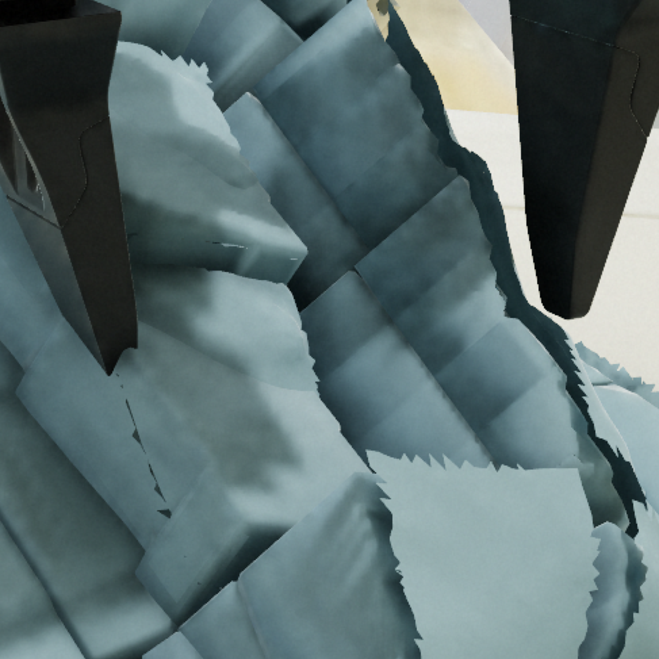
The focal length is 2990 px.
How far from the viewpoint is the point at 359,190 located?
0.55m

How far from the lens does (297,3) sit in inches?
22.77

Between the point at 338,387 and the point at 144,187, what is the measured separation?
0.05 meters

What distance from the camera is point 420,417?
20.19 inches

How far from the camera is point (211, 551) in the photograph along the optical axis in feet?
1.54

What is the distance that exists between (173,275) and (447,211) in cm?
5.3

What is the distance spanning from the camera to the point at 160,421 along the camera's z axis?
483 mm

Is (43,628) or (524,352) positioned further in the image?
(524,352)

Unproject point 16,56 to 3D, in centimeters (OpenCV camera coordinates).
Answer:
(-4.7, -4.1, 45.2)

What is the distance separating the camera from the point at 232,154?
544mm

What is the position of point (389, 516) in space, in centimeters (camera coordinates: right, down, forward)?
(0.9, 2.8, 45.0)

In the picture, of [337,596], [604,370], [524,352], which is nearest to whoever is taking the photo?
[337,596]

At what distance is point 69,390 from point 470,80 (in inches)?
23.27

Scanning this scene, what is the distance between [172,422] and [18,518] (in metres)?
0.03

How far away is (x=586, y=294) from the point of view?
527 mm

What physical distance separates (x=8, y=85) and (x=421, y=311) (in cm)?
9.9

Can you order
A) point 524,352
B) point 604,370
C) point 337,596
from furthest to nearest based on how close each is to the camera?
point 604,370, point 524,352, point 337,596

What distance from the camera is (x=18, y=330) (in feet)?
1.68

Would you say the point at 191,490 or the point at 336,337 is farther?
the point at 336,337

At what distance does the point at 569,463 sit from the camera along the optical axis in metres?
0.49

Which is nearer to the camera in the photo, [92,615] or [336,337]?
[92,615]

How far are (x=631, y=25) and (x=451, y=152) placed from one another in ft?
0.20

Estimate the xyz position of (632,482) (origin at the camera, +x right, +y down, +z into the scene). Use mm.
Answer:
(52, 26, 512)
